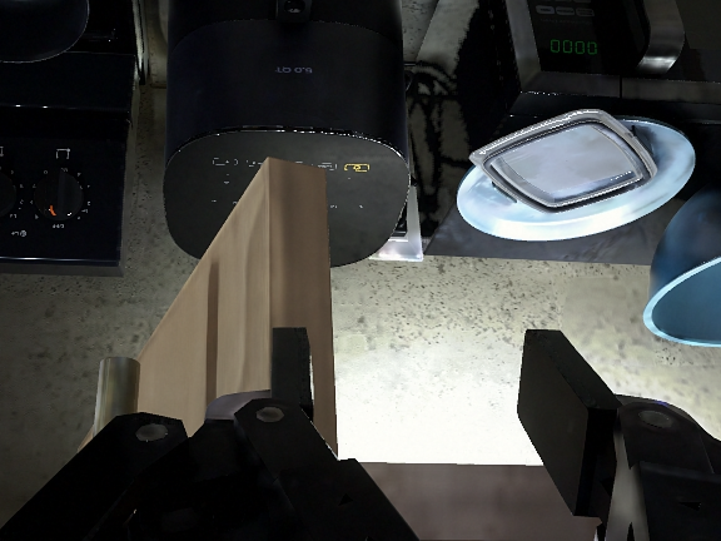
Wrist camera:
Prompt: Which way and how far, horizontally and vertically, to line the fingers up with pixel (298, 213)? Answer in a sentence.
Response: The gripper is lined up with pixel (298, 213) once it moves 24 mm left and 21 mm up.

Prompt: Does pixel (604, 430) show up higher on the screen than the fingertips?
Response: No.

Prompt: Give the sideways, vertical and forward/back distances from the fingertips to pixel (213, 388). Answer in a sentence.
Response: The gripper-frame move from the fingertips to pixel (213, 388) is 50 mm left, 37 mm down and 60 mm forward.

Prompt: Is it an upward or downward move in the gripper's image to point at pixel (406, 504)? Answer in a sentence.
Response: To face pixel (406, 504) head-on, the arm should shift in its camera frame down.

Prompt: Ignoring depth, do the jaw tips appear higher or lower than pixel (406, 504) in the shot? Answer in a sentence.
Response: In the shot, the jaw tips appear higher than pixel (406, 504).

